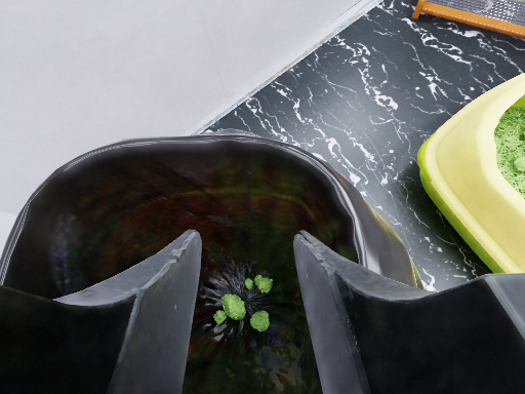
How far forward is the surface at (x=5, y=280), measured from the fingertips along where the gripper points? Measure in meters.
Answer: 0.017 meters
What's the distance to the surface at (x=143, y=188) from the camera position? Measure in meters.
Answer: 0.284 meters
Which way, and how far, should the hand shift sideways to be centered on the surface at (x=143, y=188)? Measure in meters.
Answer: 0.102 meters to the left
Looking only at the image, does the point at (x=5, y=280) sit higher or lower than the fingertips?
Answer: Lower
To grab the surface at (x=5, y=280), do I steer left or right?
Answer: Left
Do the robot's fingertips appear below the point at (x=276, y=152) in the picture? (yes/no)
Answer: Yes
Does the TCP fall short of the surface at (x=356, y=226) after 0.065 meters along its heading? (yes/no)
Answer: No
